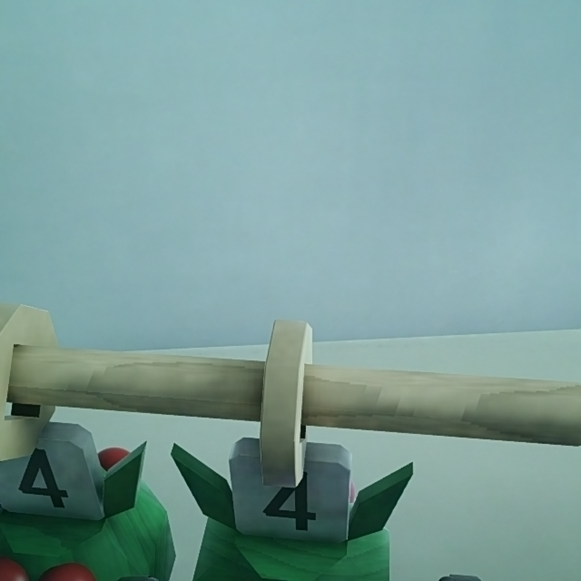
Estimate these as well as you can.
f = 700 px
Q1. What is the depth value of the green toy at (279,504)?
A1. 11.9 cm

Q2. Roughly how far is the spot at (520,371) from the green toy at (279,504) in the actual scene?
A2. 24.5 cm

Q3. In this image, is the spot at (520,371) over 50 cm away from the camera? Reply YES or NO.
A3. NO

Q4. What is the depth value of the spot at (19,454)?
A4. 11.0 cm

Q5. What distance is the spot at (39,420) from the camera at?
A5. 11.6 cm

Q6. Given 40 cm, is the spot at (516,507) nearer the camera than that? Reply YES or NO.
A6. YES

